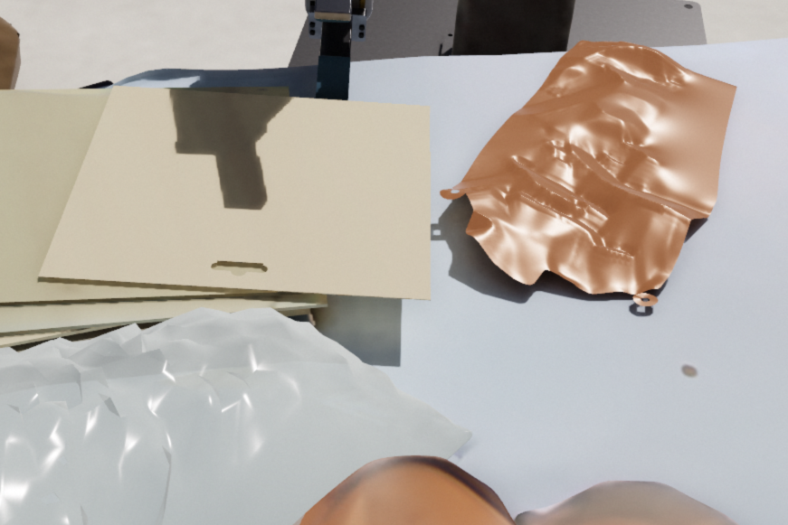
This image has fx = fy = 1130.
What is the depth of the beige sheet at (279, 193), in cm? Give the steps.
True span: about 19.1 cm
Opposite edges: (76, 181), (430, 202)
Span in the image = sqrt((430 - 76)^2 + (202 - 181)^2) = 355 px
Distance from the camera = focal length * true span / span in the image = 1130 * 19.1 / 355 = 60.8 cm
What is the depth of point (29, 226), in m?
0.577
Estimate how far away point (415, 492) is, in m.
0.461
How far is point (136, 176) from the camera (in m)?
0.611
